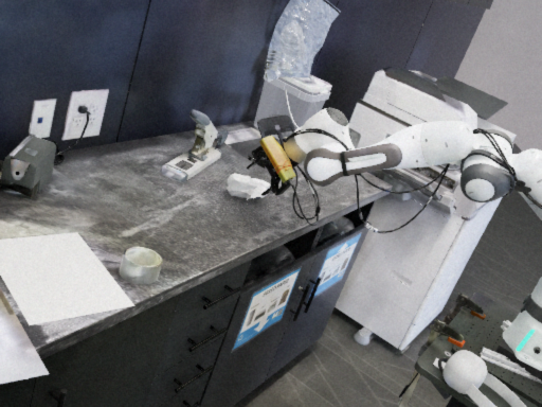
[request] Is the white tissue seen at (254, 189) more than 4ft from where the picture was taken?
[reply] Yes.
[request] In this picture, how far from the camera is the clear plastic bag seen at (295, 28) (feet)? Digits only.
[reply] 7.9
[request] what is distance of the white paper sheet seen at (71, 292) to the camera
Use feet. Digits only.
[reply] 4.3
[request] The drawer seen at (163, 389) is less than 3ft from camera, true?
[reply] No.
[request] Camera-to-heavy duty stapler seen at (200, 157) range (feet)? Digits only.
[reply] 6.9
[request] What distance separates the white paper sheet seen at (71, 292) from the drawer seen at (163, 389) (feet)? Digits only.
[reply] 1.7
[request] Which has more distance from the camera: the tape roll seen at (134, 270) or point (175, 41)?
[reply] point (175, 41)
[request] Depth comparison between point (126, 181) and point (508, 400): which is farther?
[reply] point (126, 181)
